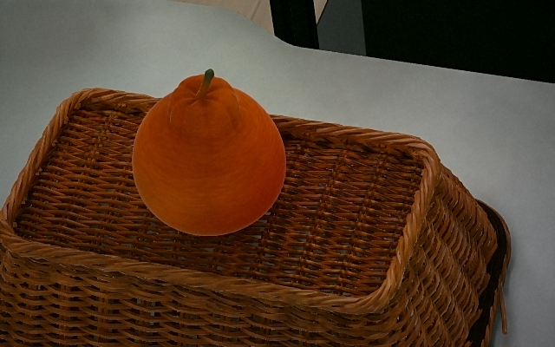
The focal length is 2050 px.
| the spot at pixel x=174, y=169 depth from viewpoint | 109.4 cm |
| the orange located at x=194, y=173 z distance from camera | 109.1 cm |
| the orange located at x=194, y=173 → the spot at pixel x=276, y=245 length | 7.4 cm |
